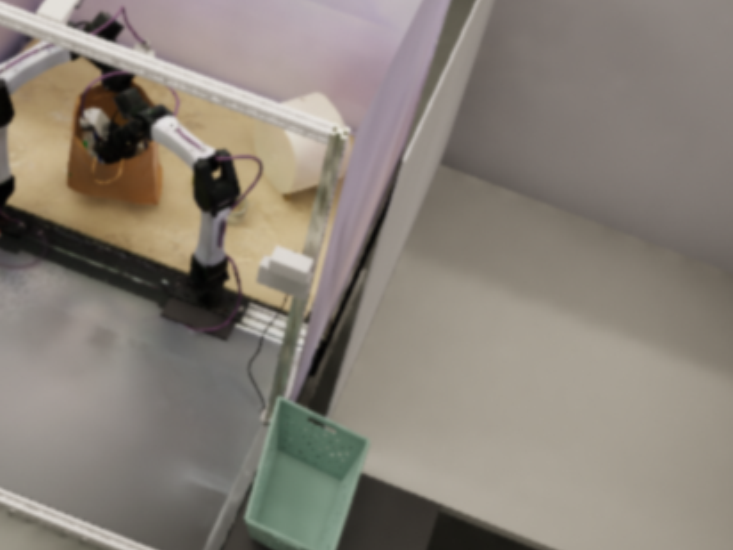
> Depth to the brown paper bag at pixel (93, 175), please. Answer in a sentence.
In camera coordinates, the brown paper bag at pixel (93, 175) has a depth of 9.4 feet.
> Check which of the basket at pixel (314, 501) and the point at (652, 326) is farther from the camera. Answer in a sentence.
Of the basket at pixel (314, 501) and the point at (652, 326), the one farther from the camera is the point at (652, 326).
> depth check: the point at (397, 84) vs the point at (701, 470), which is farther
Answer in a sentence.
Comparing the point at (397, 84) with the point at (701, 470), the object at greater depth is the point at (701, 470).
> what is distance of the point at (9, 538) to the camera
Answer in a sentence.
The distance from the camera to the point at (9, 538) is 8.4 feet.
